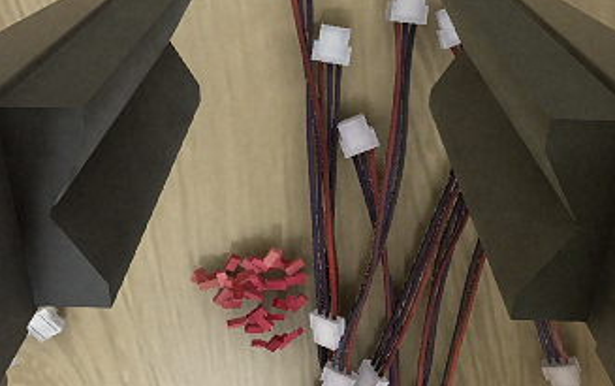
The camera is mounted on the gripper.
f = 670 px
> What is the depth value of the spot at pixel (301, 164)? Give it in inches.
Close to 7.5 inches.
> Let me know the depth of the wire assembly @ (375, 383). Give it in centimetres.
It's 20.3 centimetres away.
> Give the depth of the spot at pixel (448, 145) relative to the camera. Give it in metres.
About 0.096 metres.
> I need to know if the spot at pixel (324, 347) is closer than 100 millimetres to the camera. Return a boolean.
False
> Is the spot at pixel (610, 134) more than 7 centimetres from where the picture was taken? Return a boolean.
False
